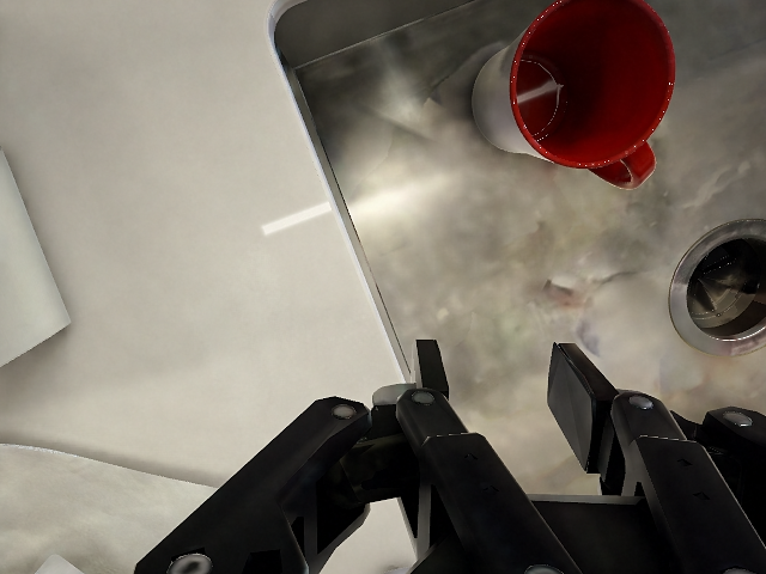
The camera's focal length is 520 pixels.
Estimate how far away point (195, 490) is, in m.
0.24
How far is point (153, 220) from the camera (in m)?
0.22
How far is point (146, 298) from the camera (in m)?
0.22
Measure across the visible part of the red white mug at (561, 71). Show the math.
Actual size ≈ 9.6 cm
Opposite edges: (500, 51), (667, 106)
Size in pixels = √((667 - 500)² + (106 - 51)²) = 176 px
